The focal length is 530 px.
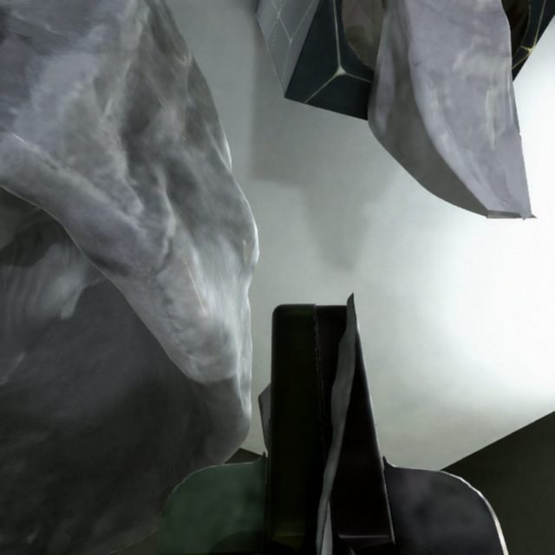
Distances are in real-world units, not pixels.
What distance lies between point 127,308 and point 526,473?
762 millimetres

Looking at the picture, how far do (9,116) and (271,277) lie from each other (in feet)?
1.39

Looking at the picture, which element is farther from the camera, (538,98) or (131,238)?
(538,98)

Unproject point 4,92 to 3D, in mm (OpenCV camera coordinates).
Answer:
(-54, -37, 105)

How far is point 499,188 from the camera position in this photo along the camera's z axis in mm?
216

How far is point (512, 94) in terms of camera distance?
0.23 meters

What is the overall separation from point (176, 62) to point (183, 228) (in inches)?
2.38

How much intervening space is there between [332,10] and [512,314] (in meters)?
0.48

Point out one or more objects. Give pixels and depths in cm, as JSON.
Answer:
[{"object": "tissue", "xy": [345, 381], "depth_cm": 6.4}]

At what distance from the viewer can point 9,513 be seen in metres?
0.27

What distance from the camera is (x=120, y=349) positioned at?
300 mm

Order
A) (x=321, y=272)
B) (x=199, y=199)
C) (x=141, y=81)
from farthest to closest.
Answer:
1. (x=321, y=272)
2. (x=199, y=199)
3. (x=141, y=81)

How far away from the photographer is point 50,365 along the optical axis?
1.039 ft

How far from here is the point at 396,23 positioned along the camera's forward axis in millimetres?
229

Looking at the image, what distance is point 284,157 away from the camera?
43.1cm

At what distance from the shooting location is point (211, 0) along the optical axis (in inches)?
13.53

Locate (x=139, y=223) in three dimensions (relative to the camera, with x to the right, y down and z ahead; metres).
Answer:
(-0.031, -0.012, 0.119)

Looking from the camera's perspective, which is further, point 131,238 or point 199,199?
point 199,199
